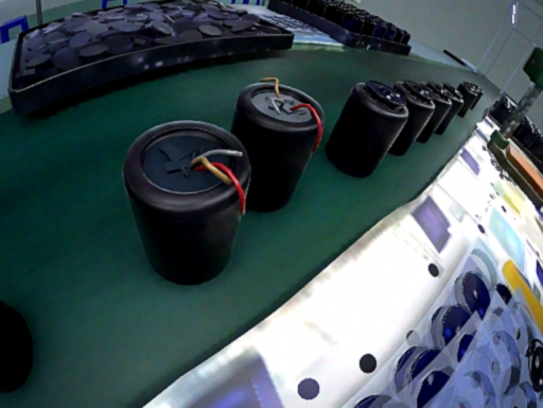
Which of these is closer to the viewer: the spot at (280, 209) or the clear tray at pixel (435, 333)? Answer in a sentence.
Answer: It looks like the clear tray at pixel (435, 333) is nearer.
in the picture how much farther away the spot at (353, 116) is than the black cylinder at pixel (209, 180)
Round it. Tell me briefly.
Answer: 11 centimeters behind.
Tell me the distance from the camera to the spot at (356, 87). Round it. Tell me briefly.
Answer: I'd say 23 centimeters.
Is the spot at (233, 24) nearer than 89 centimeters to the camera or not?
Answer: Yes.
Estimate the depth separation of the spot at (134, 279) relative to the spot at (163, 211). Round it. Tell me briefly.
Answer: That's about 5 centimeters.
